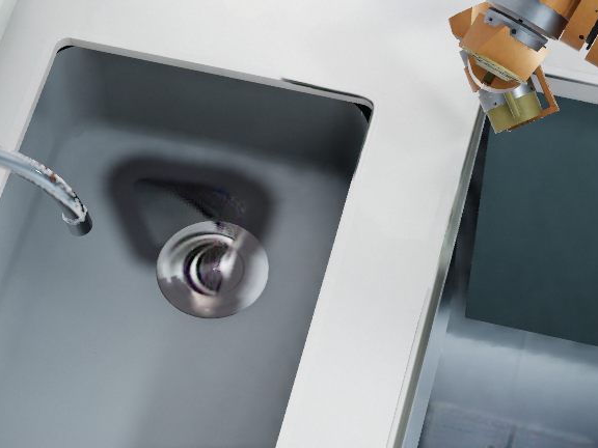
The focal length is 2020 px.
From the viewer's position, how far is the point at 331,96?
244.1 cm

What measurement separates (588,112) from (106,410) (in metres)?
0.70

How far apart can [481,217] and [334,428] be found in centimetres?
68.5

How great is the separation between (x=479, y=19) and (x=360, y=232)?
509 millimetres

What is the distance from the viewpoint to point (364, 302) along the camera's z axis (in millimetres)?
2277

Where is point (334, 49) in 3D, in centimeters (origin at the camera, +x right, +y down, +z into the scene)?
(4.4, -21.3, 246.1)

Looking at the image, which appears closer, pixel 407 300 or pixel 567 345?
pixel 407 300

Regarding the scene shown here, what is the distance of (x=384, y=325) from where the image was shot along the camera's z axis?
7.421 ft

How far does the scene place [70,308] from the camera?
2.51 m

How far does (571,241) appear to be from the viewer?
2797mm

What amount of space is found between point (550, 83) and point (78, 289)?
2.096ft

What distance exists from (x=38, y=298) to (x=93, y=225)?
123mm

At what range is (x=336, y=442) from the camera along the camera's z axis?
7.177 feet

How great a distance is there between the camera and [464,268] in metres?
3.22

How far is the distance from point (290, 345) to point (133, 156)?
0.35 metres

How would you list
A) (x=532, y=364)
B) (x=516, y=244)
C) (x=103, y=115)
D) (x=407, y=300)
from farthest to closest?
(x=532, y=364), (x=516, y=244), (x=103, y=115), (x=407, y=300)

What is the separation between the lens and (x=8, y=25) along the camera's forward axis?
248.3 centimetres

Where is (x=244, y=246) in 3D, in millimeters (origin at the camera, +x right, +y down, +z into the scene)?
(-69, 28, 2553)

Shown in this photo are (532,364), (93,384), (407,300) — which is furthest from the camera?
(532,364)

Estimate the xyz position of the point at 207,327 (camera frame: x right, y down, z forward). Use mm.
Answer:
(-114, 128, 2494)

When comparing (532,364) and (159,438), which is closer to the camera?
(159,438)

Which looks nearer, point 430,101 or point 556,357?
point 430,101

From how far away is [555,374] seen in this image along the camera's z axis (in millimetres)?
3118
